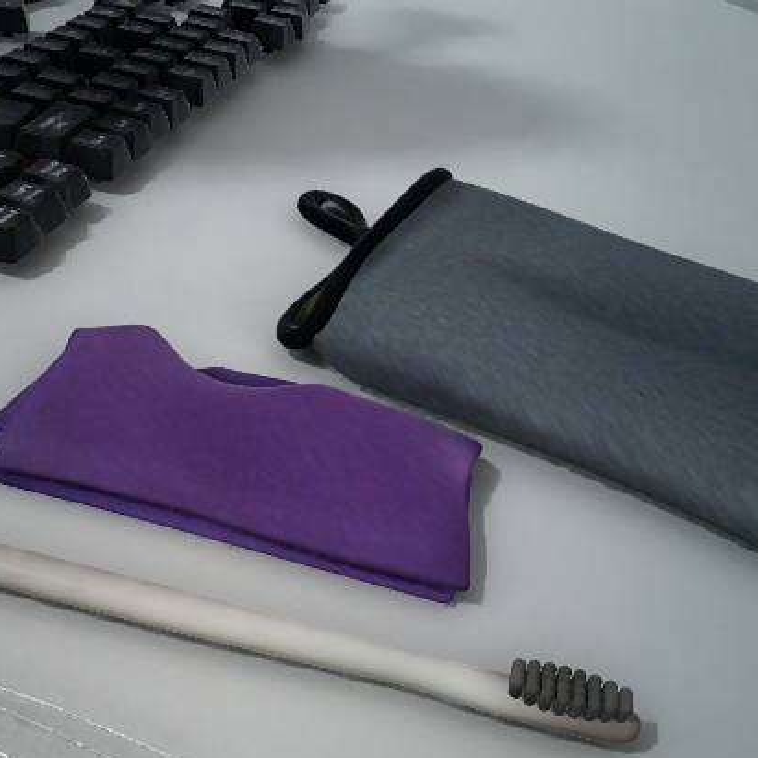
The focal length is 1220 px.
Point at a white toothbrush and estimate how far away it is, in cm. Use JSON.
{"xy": [581, 710], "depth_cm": 21.7}
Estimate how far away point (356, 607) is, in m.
0.245
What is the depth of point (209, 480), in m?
0.264
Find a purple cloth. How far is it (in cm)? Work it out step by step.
Location: (207, 452)
Edge pixels: (22, 390), (468, 511)
Size in the image = √((468 − 22)² + (511 − 390)²) = 462 px
Physical size ≈ 10.4 cm
Depth = focal length × physical size ÷ size in the image = 1220 × 10.4 ÷ 462 = 27.5 cm
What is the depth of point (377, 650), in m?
0.225
